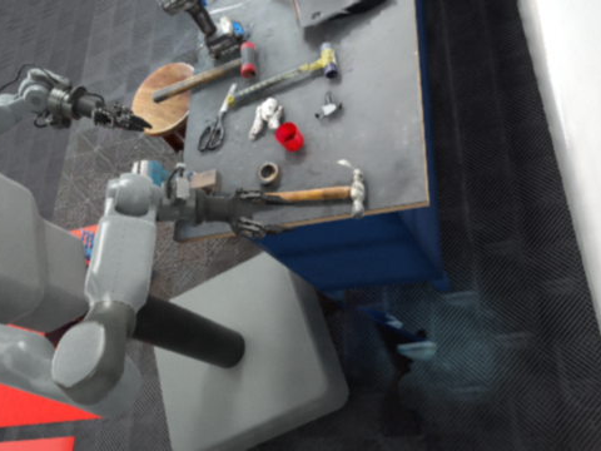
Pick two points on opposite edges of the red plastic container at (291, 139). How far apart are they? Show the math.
True size ≈ 7.2 cm
Opposite edges: (280, 124), (298, 149)
Size in pixels = √((298 - 280)² + (149 - 124)²) = 31 px
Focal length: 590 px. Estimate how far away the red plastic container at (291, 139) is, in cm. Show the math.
Distance from the camera = focal length · true size / size in pixels = 590 · 7.2 / 31 = 137.0 cm
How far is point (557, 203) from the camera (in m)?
2.00
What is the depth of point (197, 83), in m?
1.57
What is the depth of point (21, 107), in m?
1.42
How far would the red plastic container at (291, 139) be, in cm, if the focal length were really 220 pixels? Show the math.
Distance from the camera = focal length · true size / size in pixels = 220 · 7.2 / 31 = 51.1 cm
